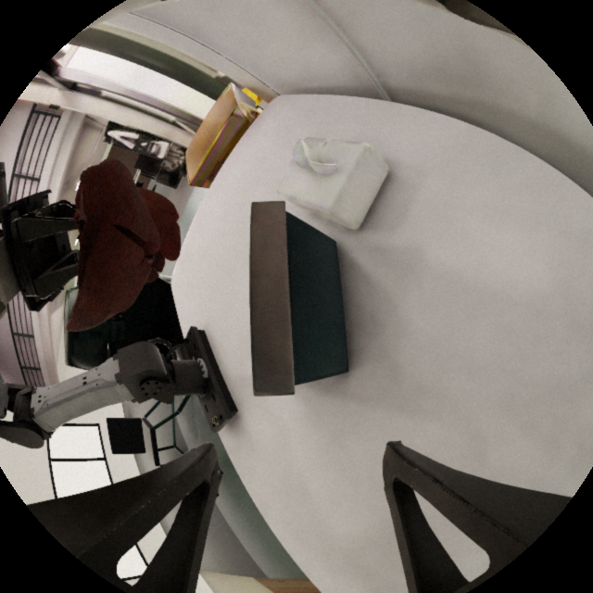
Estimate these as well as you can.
In the wrist view, the vertical jog that puts the tool tip in line with pixel (271, 248) is 0.08 m up.
In the photo, pixel (351, 363) is found to the right of the gripper.
Pixel (397, 384) is located 0.16 m from the end effector's fingertips.
The lateral move that lines the hand up with pixel (271, 248) is 0.02 m to the left.
